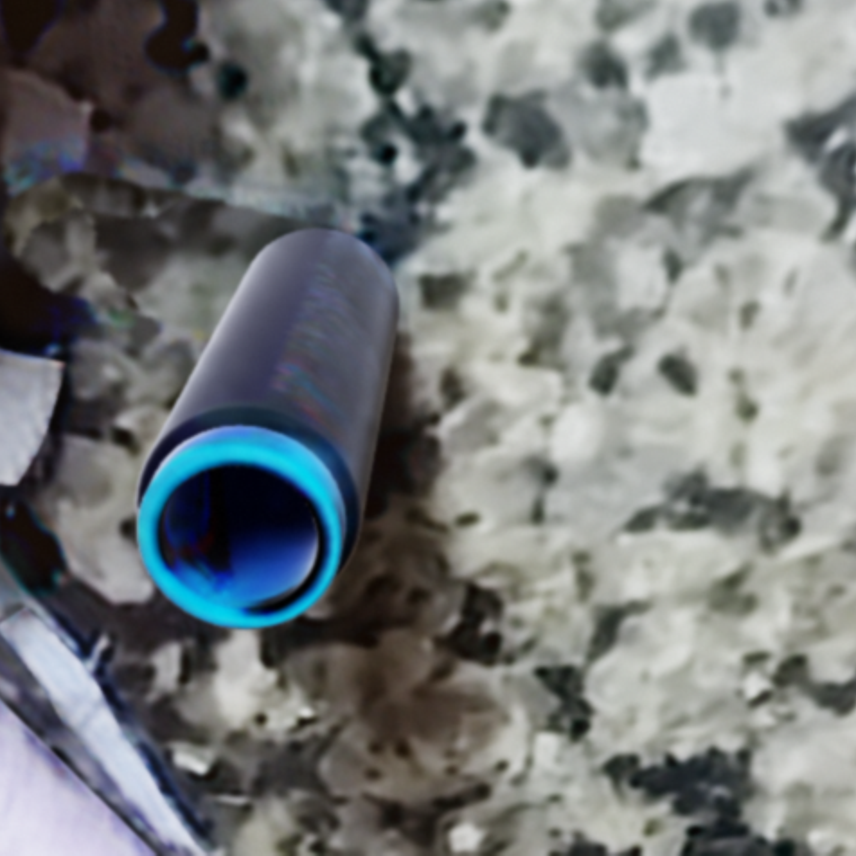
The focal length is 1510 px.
How far does the thin grey strip at (87, 720) sit from the gripper fingertips? Use a full sentence.
From the end effector fingertips to the thin grey strip at (87, 720) it is 11.3 centimetres.
How much farther forward along the tool axis is the spot at (288, 500) than the fingertips? Use a full sentence.
For the fingertips to be even with the spot at (288, 500), the arm must advance 5.0 centimetres.
Left or right: which way must the jaws travel to line up with the spot at (288, 500)? Use a full sentence.
To reach the spot at (288, 500), the hand has to go left.
